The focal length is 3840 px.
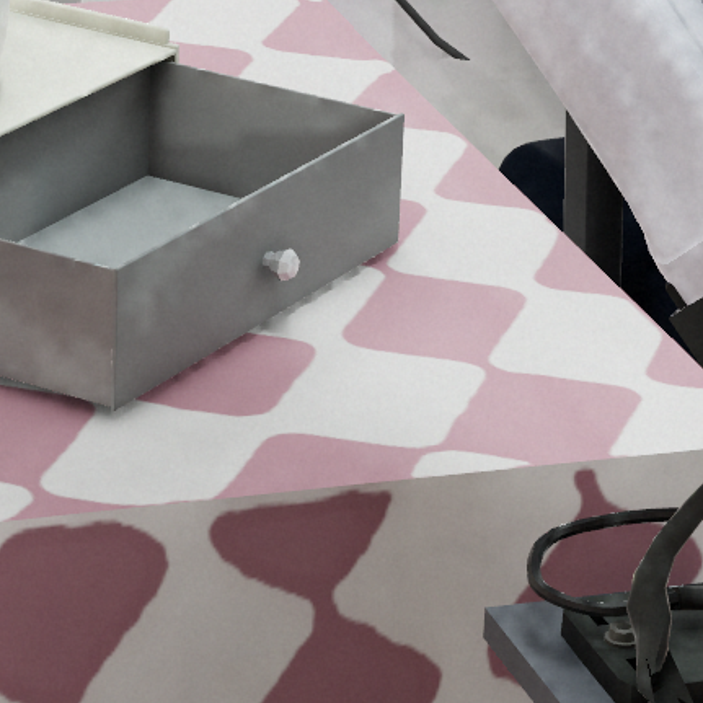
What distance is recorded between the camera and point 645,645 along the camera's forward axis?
129.4 cm

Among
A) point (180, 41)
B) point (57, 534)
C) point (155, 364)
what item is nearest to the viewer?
point (57, 534)

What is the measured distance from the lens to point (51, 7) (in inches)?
70.28

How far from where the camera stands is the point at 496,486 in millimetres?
1513

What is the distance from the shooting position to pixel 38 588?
1464mm

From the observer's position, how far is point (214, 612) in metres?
1.49

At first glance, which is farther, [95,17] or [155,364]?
[95,17]

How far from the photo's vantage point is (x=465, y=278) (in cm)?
169.6

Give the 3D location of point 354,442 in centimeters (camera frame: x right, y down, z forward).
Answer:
(0.1, 3.6, 152.8)

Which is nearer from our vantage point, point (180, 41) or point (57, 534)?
point (57, 534)

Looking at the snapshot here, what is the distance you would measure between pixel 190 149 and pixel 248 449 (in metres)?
0.28

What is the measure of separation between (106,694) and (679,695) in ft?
0.94

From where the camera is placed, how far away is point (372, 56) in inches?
77.72

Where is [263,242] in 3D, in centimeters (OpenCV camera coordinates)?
(-3.7, -4.6, 161.4)

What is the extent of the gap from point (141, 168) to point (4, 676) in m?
0.37

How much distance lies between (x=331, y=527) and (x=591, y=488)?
109mm

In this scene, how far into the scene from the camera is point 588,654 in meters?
1.33

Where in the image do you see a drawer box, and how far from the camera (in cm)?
(97,273), 152.2 cm
